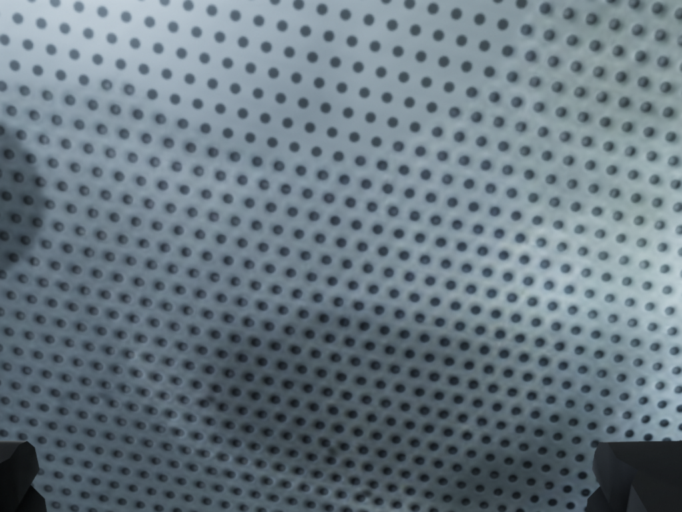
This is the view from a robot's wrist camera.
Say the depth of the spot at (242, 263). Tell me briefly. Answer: 174 millimeters or so.
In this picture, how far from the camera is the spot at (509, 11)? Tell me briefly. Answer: The spot at (509, 11) sits about 154 millimeters away.
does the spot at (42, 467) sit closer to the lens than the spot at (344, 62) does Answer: no
